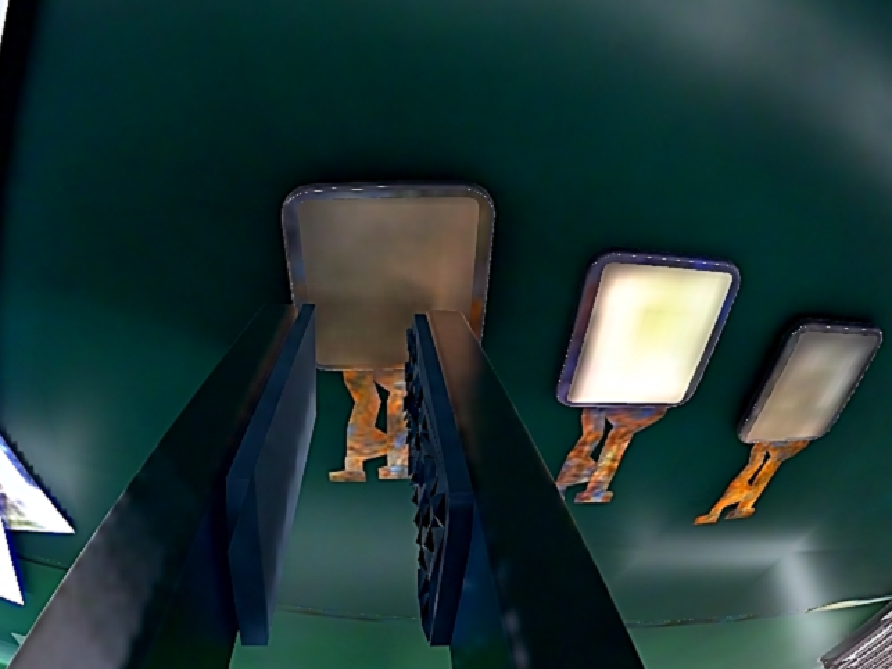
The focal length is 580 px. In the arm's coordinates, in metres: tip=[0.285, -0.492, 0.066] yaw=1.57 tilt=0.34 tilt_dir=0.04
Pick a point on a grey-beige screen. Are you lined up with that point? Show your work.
Grey-beige screen: pixel (808, 365)
Spot straight below the gripper: (361, 326)
Offset right in the picture ≈ 0.104 m
Offset up in the picture ≈ -0.005 m
Picture right, in the arm's axes = (cos(yaw), sin(yaw)) = (cos(1.57), sin(1.57)) = (0.001, 1.000)
Picture up, in the arm's axes = (-sin(yaw), cos(yaw)) = (-1.000, 0.001)
Move = offset right * picture right + offset up * picture up = 0.104 * (0.001, 1.000) + (-0.005) * (-1.000, 0.001) = (0.005, 0.104) m
Goal = tip + move = (0.285, -0.492) + (0.005, 0.104) = (0.290, -0.388) m
Length of the move = sqrt(0.005^2 + 0.104^2) = 0.104 m
Lined up (within 0.02 m)? 0.104 >= 0.02, so no
